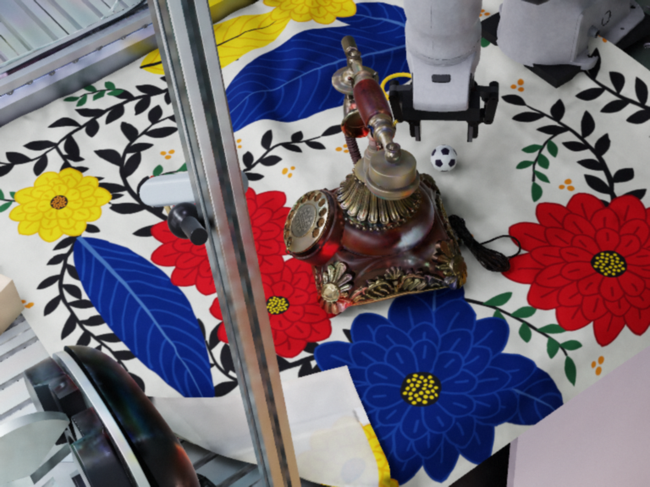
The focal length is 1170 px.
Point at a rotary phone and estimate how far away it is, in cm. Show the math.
Pixel: (342, 248)
Opposite edges: (285, 252), (440, 197)
Size in pixels = √((440 - 285)² + (252 - 197)²) = 164 px
True size ≈ 21.7 cm
Distance = focal length · true size / size in pixels = 1170 · 21.7 / 164 = 154.8 cm
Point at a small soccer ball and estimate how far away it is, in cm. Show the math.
Pixel: (438, 158)
Opposite edges: (444, 144), (444, 171)
Size in pixels = 171 - 144 = 27 px
True size ≈ 3.6 cm
Distance = focal length · true size / size in pixels = 1170 · 3.6 / 27 = 156.0 cm
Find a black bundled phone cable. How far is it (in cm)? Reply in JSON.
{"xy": [498, 266], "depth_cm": 145.3}
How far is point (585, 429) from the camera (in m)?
1.59
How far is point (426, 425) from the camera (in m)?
1.31
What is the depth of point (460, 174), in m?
1.57
